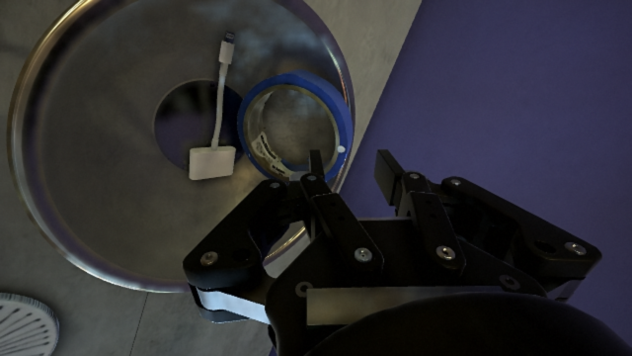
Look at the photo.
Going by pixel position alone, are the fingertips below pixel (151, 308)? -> no
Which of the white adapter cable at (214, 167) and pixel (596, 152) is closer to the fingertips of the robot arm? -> the white adapter cable
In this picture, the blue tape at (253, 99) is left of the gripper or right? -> left
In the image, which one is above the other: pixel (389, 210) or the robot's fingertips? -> the robot's fingertips
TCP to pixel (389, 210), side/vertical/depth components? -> right 8.4 centimeters, down 12.7 centimeters, forward 11.2 centimeters
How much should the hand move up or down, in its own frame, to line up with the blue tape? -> up 3.5 centimeters
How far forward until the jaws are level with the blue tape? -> approx. 4.3 centimeters
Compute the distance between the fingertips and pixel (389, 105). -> approx. 21.6 centimeters
